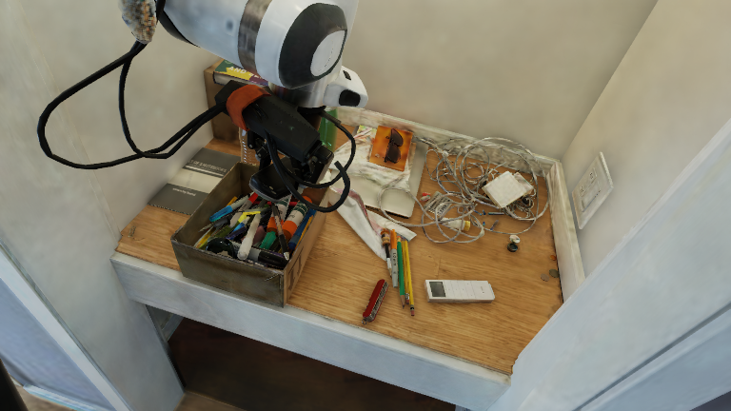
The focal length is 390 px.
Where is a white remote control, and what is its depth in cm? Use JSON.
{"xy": [433, 291], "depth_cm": 73.6}
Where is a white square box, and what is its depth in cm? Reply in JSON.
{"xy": [506, 187], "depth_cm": 94.6}
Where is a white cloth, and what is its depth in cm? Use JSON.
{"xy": [358, 217], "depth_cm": 83.1}
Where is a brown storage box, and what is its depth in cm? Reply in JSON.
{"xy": [207, 262], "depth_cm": 63.8}
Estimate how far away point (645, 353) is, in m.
0.36
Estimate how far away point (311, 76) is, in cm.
38.6
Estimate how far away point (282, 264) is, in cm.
66.7
